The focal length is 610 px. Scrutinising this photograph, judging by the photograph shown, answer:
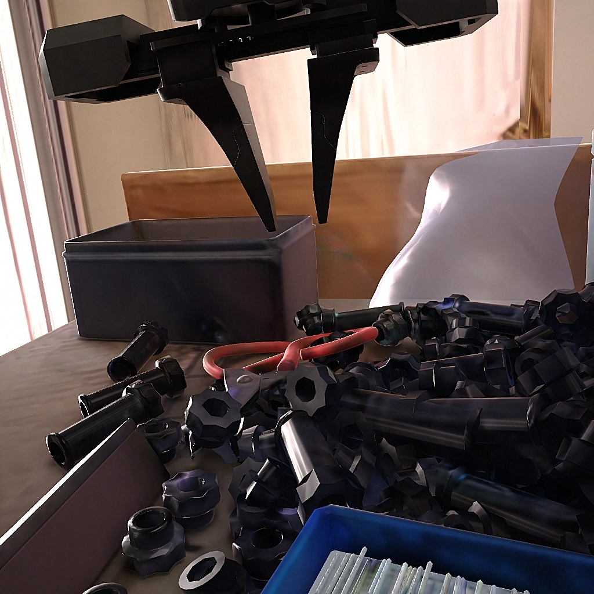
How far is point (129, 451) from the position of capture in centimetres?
20.8

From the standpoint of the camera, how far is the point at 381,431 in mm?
199

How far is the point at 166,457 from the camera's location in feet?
0.76

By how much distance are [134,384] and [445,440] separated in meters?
0.14

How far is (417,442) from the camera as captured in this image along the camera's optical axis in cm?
19.0

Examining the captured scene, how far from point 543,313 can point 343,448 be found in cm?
10.7

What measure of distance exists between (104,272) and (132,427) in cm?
17.8

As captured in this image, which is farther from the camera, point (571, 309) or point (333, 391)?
point (571, 309)

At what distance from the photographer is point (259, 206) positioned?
280mm

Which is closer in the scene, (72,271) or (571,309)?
(571,309)

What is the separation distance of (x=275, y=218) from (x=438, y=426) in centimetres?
14.2

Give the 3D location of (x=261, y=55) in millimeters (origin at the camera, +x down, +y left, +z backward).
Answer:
(-107, 16, -270)

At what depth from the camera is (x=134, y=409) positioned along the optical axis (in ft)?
0.83

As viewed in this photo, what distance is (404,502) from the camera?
0.561 feet

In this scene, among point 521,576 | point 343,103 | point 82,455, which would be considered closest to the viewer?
point 521,576

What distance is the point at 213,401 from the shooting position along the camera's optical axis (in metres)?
0.20

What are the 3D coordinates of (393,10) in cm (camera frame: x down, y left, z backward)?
(-12.1, -4.1, -25.6)

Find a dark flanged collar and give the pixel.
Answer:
[146,545]
